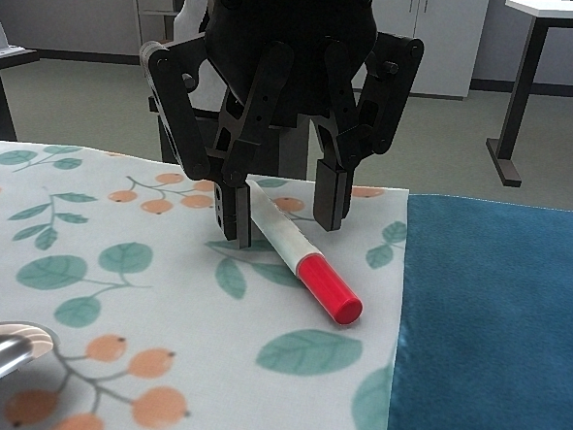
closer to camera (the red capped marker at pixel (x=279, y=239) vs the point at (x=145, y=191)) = red capped marker at pixel (x=279, y=239)
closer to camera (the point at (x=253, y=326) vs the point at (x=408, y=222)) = point at (x=253, y=326)
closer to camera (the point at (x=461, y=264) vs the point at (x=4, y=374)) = point at (x=4, y=374)
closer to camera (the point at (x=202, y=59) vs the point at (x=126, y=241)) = point at (x=202, y=59)
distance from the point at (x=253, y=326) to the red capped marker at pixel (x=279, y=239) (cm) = 6
